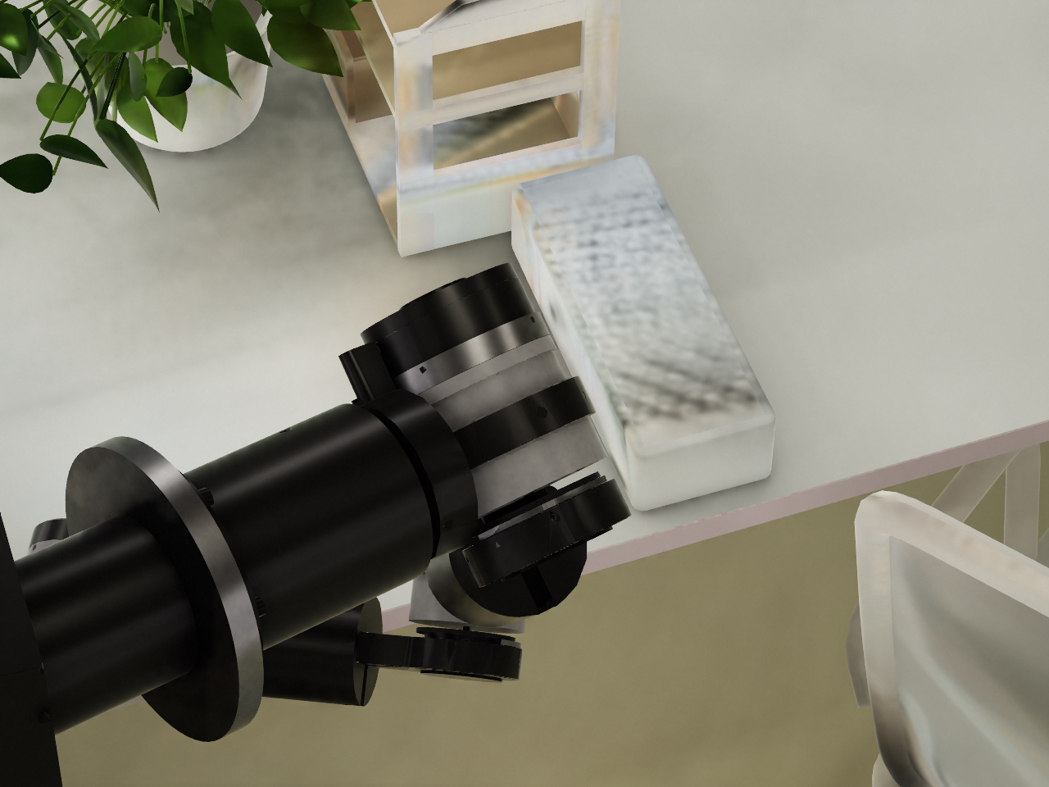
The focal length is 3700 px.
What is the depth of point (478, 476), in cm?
199.9
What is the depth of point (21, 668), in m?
1.788
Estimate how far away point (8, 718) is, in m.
1.807
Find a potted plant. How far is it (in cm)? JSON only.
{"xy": [190, 95], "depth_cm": 288.9}
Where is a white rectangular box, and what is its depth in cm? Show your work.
Position in the image: (619, 217)
Endpoints: (567, 365), (715, 296)
Size in the image = sqrt((715 - 567)^2 + (365 - 296)^2) = 163 px
Physical size: about 12.5 cm
Depth = focal length * physical size / size in the image = 3700 * 12.5 / 163 = 283.7 cm
